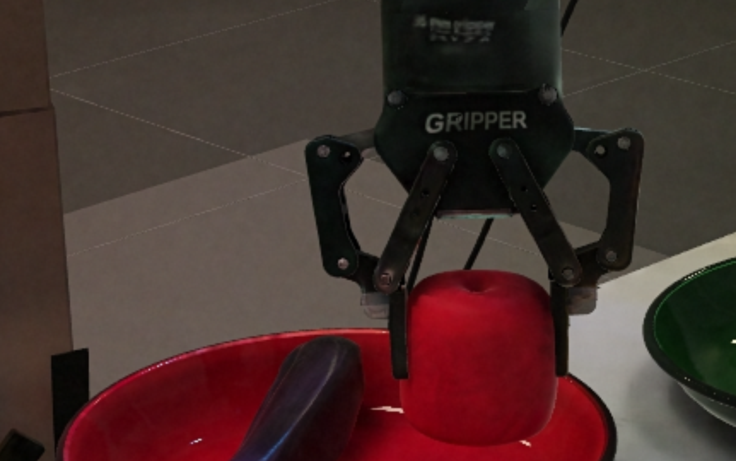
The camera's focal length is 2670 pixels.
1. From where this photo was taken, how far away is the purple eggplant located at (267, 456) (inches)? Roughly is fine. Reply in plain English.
Roughly 45 inches.
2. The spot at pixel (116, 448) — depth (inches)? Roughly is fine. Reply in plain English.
I'd say 48 inches.
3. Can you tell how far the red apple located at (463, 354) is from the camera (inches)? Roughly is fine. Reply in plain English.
Roughly 43 inches from the viewpoint.
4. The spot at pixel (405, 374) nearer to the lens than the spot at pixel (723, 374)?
yes
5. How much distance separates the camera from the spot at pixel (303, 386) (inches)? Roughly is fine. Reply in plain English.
47 inches.
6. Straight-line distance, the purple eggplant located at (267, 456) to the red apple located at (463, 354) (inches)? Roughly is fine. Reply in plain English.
They're about 4 inches apart.
